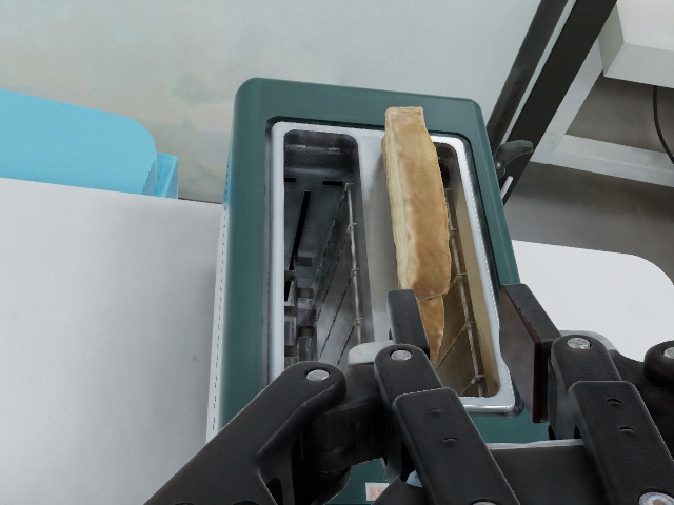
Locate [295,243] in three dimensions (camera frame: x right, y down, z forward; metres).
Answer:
(-0.023, -0.005, 0.403)

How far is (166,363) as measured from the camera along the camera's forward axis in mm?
440

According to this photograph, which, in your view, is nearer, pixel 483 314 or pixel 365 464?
pixel 365 464

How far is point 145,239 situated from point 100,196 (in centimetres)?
4.8

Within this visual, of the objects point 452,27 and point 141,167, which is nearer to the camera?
point 141,167

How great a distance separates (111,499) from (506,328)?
0.898ft

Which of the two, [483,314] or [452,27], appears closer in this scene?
[483,314]

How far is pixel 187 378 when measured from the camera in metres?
0.437

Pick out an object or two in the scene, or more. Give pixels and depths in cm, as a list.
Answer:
- bread slice [428, 201]: 26.8 cm

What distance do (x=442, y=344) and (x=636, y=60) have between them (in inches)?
25.75

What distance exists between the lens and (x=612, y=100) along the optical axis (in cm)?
151.8

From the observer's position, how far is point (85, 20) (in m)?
0.865

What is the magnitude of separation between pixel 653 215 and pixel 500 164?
78.7 cm

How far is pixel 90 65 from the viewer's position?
3.016ft

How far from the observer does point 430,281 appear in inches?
10.55

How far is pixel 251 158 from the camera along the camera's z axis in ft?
1.077

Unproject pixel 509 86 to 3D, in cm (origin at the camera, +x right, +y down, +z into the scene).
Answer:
(14.2, -13.7, 60.7)

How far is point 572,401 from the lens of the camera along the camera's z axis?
0.140 m
